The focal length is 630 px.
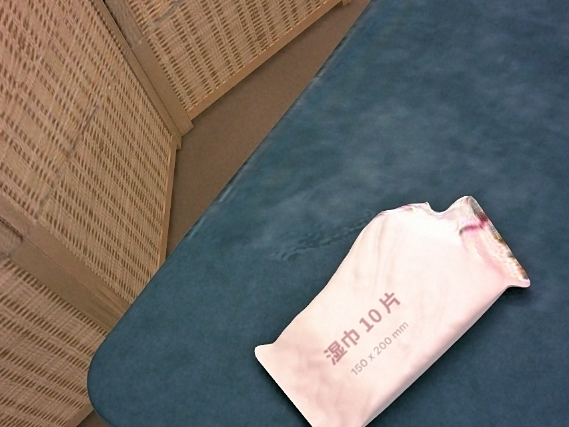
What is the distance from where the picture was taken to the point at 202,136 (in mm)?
1480

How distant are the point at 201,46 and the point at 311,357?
1064 mm

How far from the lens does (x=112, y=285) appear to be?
1.07m

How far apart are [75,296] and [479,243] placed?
2.320ft

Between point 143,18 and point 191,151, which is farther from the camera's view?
point 191,151

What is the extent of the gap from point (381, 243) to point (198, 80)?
42.30 inches

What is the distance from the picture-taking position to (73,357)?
1.06 metres

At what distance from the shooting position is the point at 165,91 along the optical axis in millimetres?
1362

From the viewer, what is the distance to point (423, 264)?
0.41 metres

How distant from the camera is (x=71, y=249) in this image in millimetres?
941

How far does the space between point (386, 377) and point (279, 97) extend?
116.6 cm

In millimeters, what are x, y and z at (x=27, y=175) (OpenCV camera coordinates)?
(-340, -51, 840)

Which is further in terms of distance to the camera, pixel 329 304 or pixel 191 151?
pixel 191 151

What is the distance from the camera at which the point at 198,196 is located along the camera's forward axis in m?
1.41

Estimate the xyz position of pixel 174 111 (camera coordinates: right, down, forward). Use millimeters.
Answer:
(-247, -230, 1419)

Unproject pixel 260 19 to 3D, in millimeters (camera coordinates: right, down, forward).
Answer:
(-54, -436, 1418)

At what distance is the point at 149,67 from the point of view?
4.233 feet

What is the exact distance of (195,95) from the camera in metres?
1.44

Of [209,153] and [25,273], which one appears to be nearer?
[25,273]

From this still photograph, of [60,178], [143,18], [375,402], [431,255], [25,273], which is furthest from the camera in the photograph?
[143,18]

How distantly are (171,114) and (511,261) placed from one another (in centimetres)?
110.6

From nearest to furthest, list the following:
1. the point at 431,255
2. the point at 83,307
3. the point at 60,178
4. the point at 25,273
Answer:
1. the point at 431,255
2. the point at 25,273
3. the point at 60,178
4. the point at 83,307

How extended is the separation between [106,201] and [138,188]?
14.8 cm
